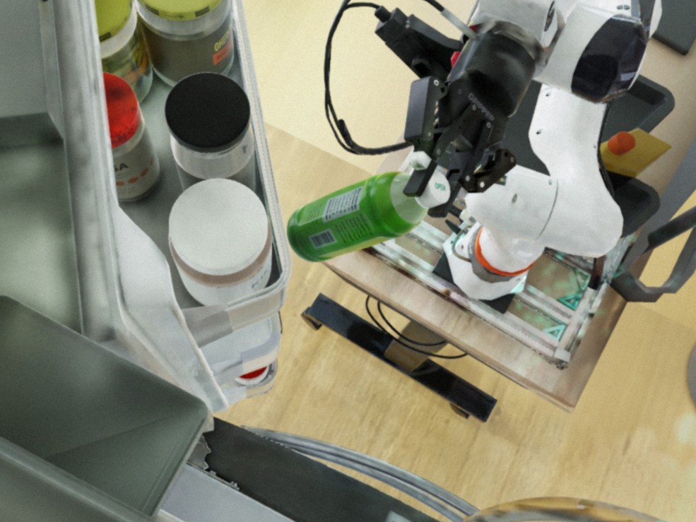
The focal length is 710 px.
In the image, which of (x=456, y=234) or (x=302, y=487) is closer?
(x=302, y=487)

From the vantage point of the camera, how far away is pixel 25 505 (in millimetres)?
297

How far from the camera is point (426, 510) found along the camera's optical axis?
6.733 ft

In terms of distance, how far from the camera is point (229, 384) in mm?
1182

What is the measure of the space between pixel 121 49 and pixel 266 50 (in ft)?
6.262

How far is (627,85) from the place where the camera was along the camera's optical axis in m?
0.762

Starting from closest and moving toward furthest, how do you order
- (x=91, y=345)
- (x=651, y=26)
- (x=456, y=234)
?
(x=91, y=345)
(x=651, y=26)
(x=456, y=234)

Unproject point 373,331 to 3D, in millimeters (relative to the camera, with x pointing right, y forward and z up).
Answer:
(73, 2010, -201)

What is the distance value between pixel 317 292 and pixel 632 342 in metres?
1.026

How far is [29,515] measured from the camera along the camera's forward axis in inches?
11.68

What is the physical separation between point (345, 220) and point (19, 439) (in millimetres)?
408

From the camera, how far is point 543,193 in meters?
1.086

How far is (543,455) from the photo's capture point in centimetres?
213.6

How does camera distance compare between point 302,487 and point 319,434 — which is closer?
point 302,487

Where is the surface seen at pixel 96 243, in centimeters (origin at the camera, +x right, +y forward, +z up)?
(-15.3, 43.0, 1.1)

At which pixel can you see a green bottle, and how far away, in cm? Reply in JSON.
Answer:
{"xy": [365, 208], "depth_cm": 68.2}

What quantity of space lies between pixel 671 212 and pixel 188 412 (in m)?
1.390

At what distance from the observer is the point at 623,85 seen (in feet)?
2.494
